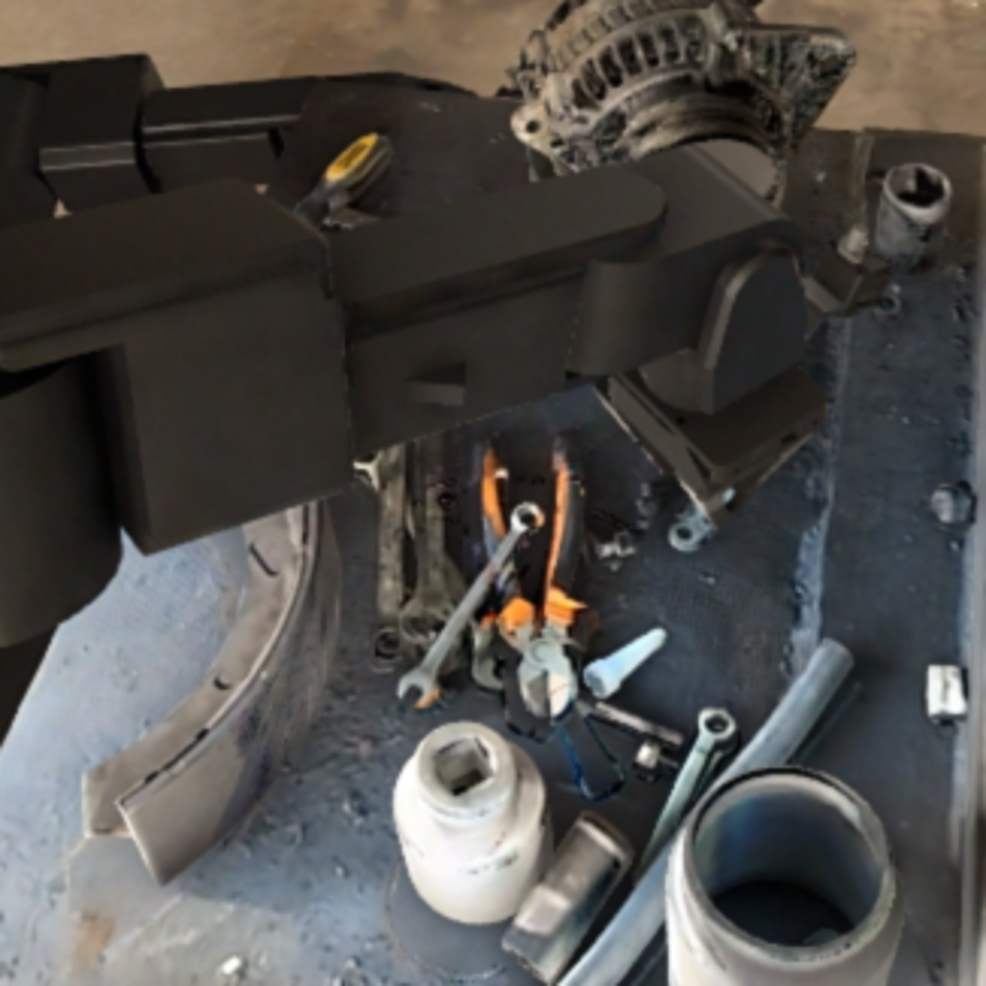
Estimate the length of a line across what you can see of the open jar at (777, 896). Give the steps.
Actual size: about 8.4 cm
Opposite edges: (669, 896), (904, 896)
Size in pixels = 904 - 669 = 235 px
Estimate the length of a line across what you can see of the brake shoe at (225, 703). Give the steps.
Actual size: about 16.4 cm
Opposite edges: (136, 844), (333, 535)
Size in pixels = sqrt((333 - 136)^2 + (844 - 535)^2) = 366 px
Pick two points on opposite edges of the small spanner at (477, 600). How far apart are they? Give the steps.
Actual size: about 10.6 cm
Opposite edges: (419, 686), (540, 508)
Size in pixels = sqrt((540 - 419)^2 + (686 - 508)^2) = 215 px
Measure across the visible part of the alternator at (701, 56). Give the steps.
Actual size: about 16.7 cm
Opposite edges: (530, 33), (846, 77)
Size in pixels = sqrt((846 - 530)^2 + (77 - 33)^2) = 319 px
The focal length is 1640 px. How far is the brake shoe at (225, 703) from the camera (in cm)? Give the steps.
Depth = focal length * actual size / size in pixels = 1640 * 16.4 / 366 = 73.5 cm
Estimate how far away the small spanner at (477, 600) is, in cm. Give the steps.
Depth = focal length * actual size / size in pixels = 1640 * 10.6 / 215 = 80.9 cm
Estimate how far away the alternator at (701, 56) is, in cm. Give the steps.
Depth = focal length * actual size / size in pixels = 1640 * 16.7 / 319 = 85.9 cm
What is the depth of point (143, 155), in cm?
126.4
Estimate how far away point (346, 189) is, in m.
0.99
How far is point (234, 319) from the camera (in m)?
0.53
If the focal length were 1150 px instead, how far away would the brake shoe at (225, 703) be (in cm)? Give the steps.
Depth = focal length * actual size / size in pixels = 1150 * 16.4 / 366 = 51.5 cm
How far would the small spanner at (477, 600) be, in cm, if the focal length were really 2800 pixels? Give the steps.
Depth = focal length * actual size / size in pixels = 2800 * 10.6 / 215 = 138.0 cm
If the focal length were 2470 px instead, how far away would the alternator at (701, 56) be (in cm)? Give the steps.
Depth = focal length * actual size / size in pixels = 2470 * 16.7 / 319 = 129.3 cm
